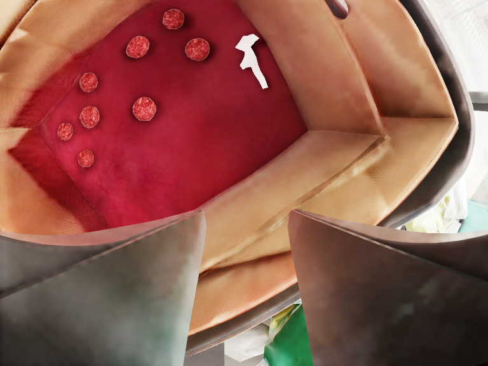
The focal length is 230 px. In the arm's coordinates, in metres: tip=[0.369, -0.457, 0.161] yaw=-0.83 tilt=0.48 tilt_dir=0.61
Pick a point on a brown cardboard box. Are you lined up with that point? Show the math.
Brown cardboard box: pixel (326, 51)
Where the gripper would land: (233, 156)
Gap right in the picture: about 0.073 m
Gap up in the picture: about 0.107 m
Picture right, in the arm's axes = (cos(yaw), sin(yaw)) = (cos(-0.83), sin(-0.83)) = (0.675, -0.738)
Picture up, in the arm's axes = (-sin(yaw), cos(yaw)) = (0.738, 0.675)
Move = gap right * picture right + gap up * picture up = 0.073 * (0.675, -0.738) + 0.107 * (0.738, 0.675) = (0.128, 0.018) m
New position = tip + move = (0.369, -0.457) + (0.128, 0.018) = (0.497, -0.439) m
Length of the move = sqrt(0.128^2 + 0.018^2) = 0.129 m
Lined up (within 0.02 m)? 0.129 >= 0.02, so no
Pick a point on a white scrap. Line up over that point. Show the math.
White scrap: pixel (251, 60)
Where the gripper would land: (233, 156)
Gap right in the picture: about 0.022 m
Gap up in the picture: about 0.128 m
Picture right, in the arm's axes = (cos(yaw), sin(yaw)) = (cos(-0.83), sin(-0.83)) = (0.675, -0.738)
Picture up, in the arm's axes = (-sin(yaw), cos(yaw)) = (0.738, 0.675)
Move = gap right * picture right + gap up * picture up = 0.022 * (0.675, -0.738) + 0.128 * (0.738, 0.675) = (0.109, 0.070) m
New position = tip + move = (0.369, -0.457) + (0.109, 0.070) = (0.478, -0.387) m
Length of the move = sqrt(0.109^2 + 0.070^2) = 0.130 m
Lined up before moving (within 0.02 m)? 0.130 >= 0.02, so no
